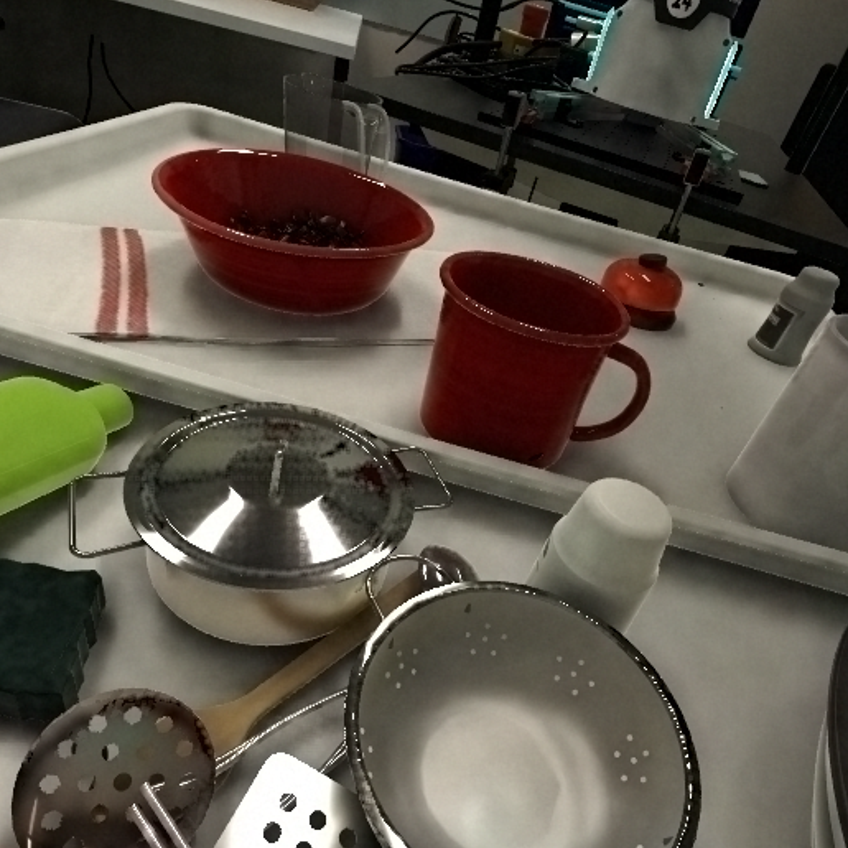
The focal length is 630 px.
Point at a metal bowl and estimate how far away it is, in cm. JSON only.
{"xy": [460, 718], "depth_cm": 20.1}
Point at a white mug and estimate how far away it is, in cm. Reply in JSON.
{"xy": [814, 486], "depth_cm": 29.7}
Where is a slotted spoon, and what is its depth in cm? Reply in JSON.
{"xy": [30, 814], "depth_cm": 15.3}
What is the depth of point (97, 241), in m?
0.396
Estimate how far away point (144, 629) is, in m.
0.210
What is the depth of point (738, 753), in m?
0.225
